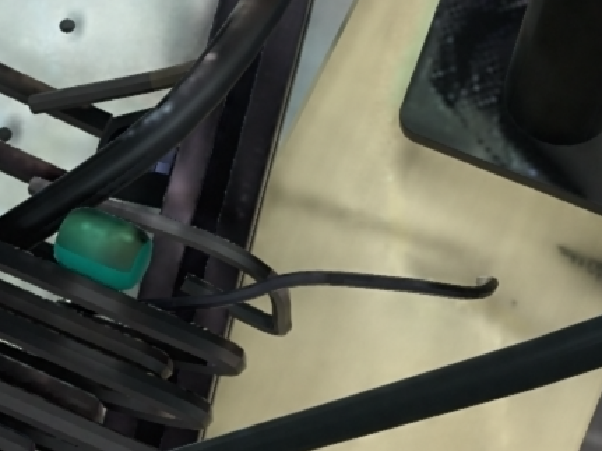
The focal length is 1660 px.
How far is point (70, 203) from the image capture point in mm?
398

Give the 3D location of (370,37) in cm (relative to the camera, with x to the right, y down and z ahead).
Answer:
(2.1, -5.8, 51.2)

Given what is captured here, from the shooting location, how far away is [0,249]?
0.376 m

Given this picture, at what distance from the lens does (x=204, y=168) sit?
1.489 feet

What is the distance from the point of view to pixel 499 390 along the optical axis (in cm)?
14.8

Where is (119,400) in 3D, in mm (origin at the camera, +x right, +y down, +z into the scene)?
(-42, 41, 387)

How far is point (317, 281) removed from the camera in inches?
15.59

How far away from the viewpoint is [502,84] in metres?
0.494

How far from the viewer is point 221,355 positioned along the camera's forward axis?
1.215ft

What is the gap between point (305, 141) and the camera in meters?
0.498

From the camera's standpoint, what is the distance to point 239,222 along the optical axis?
0.448 metres

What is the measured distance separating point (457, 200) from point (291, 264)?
0.053 metres

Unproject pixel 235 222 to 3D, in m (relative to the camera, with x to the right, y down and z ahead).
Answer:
(-0.018, -0.001, 0.448)
